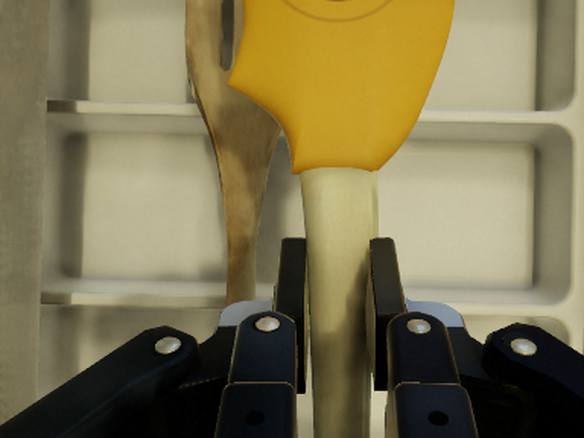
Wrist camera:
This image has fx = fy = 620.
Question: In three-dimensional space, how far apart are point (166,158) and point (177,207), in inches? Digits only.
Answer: 1

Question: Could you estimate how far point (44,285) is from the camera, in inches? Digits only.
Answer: 13

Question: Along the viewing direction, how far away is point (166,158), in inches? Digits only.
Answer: 14

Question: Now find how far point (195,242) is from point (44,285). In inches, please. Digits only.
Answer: 3

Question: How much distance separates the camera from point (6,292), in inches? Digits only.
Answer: 8

